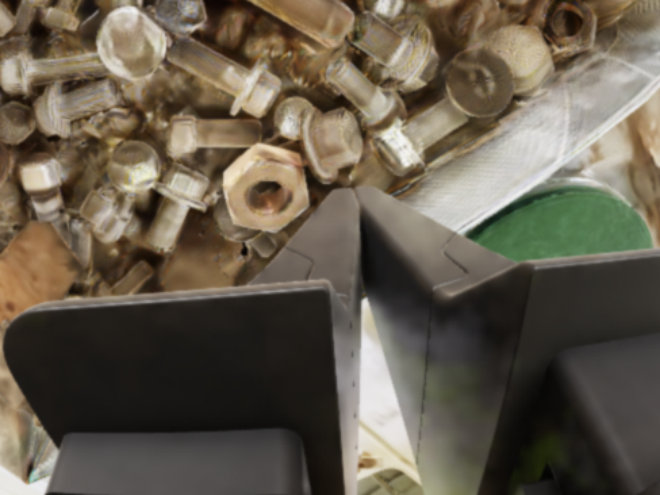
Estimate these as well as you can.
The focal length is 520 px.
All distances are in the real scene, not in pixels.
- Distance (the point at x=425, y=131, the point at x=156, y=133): 7.1 cm.
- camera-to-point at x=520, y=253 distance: 16.1 cm.
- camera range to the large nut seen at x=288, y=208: 12.5 cm.
